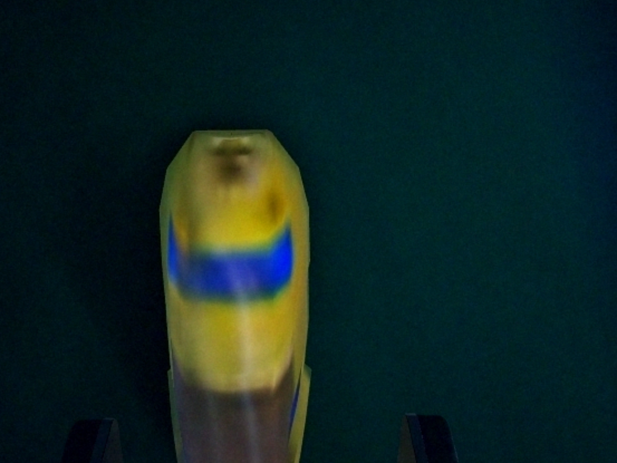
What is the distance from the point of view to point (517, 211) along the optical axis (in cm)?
16.0

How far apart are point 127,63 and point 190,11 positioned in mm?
15

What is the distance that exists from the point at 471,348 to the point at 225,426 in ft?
0.23

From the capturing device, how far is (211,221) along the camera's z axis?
0.13 metres

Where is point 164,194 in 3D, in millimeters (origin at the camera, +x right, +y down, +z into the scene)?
(-28, -7, 147)

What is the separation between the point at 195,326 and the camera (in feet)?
0.41

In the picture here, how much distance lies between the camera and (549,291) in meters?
0.17

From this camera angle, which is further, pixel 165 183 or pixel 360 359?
pixel 360 359

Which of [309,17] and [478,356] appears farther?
[478,356]

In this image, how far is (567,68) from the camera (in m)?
0.15

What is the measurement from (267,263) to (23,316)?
0.07 metres

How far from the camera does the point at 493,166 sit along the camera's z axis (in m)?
0.15

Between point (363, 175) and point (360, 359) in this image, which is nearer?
point (363, 175)

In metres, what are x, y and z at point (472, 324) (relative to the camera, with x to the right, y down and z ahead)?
(0.038, 0.021, 0.174)

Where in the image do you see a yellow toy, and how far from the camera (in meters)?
(259, 267), 0.125 meters

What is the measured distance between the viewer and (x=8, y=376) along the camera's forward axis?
0.571 ft

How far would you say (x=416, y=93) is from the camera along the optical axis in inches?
5.77

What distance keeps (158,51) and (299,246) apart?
45mm
